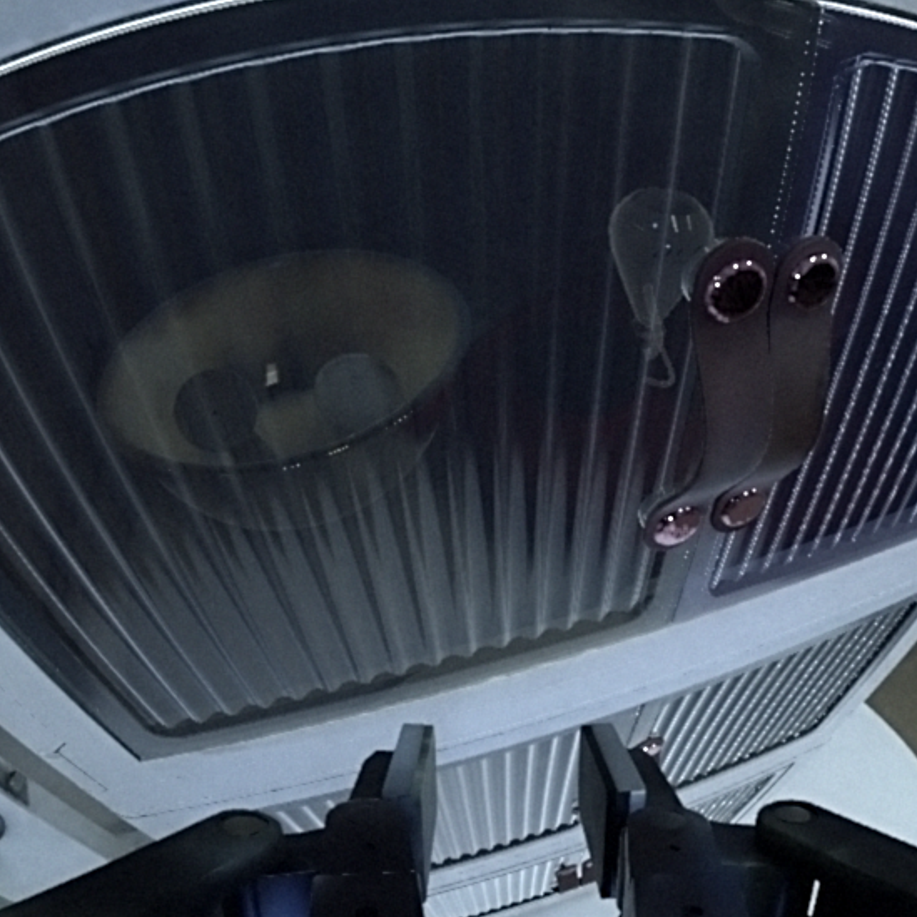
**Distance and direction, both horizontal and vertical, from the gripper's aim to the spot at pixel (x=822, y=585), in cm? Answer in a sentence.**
You point straight at the spot at pixel (x=822, y=585) after moving 13.2 centimetres right and 1.4 centimetres up.

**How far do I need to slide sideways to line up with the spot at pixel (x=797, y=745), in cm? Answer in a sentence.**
Measured sideways from the fingers, the position of the spot at pixel (x=797, y=745) is 23.2 centimetres right.

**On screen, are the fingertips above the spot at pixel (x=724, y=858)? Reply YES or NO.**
YES.

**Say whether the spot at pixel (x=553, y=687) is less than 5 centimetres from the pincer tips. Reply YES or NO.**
NO

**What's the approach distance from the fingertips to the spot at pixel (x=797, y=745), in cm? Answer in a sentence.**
Only counting the approach direction, the spot at pixel (x=797, y=745) is forward of the fingertip plane by 33.8 centimetres.

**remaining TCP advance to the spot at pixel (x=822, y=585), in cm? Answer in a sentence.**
Looking down the gripper's axis, the fingertips are behind the spot at pixel (x=822, y=585) by 12.6 centimetres.

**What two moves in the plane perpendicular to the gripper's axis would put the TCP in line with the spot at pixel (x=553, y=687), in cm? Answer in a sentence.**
The in-plane displacement from the gripper axis to the spot at pixel (x=553, y=687) amounts to 1.8 centimetres right and 1.9 centimetres down.

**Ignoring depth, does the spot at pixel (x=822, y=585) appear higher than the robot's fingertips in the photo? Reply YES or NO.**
YES.

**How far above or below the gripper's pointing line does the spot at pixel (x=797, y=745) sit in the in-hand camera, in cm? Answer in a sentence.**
Viewed through the wrist-mounted camera, the spot at pixel (x=797, y=745) is displaced vertically from the gripper's boresight by 15.2 centimetres down.

